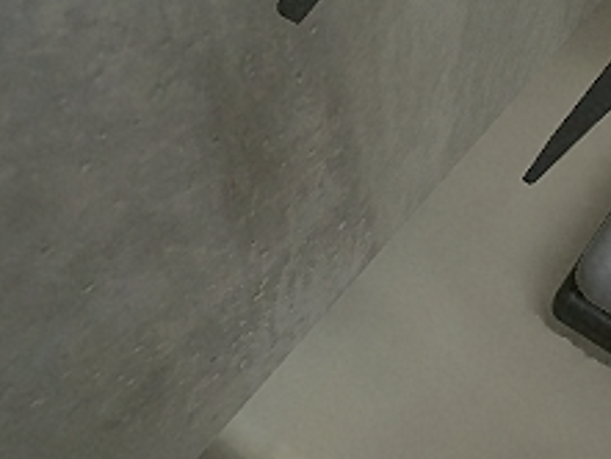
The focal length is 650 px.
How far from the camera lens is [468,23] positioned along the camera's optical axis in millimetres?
809

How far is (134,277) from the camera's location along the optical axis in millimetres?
558

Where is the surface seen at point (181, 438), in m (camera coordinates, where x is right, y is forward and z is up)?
(-0.129, 0.785, -0.235)

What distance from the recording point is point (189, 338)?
0.679 metres

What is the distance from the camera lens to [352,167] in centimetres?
76.4

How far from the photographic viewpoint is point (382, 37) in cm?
65.9

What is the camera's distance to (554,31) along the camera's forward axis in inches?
44.66

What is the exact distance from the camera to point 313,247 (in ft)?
2.613

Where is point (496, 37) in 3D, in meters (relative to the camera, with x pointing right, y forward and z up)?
(0.288, 0.913, 0.284)

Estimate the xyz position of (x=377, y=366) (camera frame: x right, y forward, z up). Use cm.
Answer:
(10.9, 90.2, -18.9)

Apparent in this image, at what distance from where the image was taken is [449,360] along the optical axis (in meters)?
0.896

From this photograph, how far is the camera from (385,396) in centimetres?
87.8
